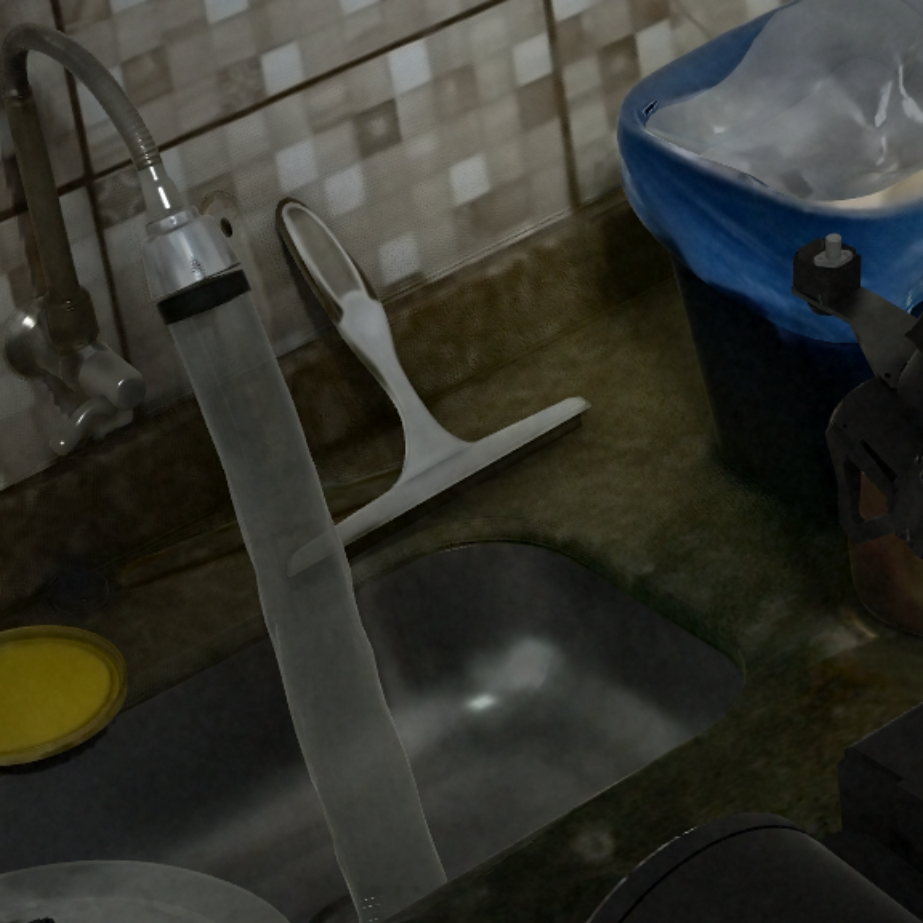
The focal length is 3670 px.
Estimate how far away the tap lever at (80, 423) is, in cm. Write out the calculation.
True size ≈ 4.2 cm
Edges: (51, 447), (110, 400)
Size in the image = sqrt((110 - 51)^2 + (447 - 400)^2) = 75 px
Depth = focal length * true size / size in the image = 3670 * 4.2 / 75 = 205.5 cm
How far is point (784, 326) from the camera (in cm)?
200.2
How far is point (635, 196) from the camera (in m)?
2.05
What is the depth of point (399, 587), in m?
2.13
